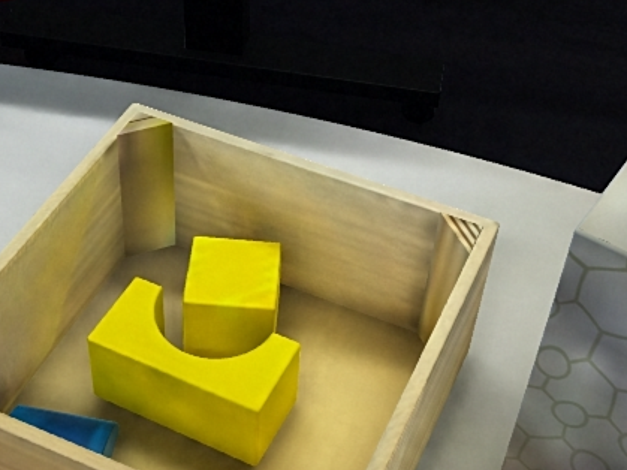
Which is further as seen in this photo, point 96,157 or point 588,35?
point 588,35

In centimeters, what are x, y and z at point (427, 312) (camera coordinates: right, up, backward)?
(3.8, -2.6, -40.8)

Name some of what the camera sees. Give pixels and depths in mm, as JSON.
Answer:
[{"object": "yellow block", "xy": [208, 401], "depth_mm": 364}]

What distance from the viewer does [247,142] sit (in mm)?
397

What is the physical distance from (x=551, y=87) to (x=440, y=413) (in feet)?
4.567

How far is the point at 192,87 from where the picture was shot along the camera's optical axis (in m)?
1.690

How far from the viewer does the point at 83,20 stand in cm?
166.1

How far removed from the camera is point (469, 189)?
0.479 metres

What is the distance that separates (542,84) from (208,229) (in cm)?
137.6

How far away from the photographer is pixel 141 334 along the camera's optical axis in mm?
374

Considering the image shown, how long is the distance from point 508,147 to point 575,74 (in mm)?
206

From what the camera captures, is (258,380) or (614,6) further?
(614,6)

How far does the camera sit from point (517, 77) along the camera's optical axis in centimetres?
174.7

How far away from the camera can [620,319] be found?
0.939ft

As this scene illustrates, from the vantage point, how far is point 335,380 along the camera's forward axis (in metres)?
0.404

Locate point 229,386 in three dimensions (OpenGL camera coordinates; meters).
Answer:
(-0.025, -0.045, -0.362)

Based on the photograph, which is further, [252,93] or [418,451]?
[252,93]

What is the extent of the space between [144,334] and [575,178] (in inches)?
50.97
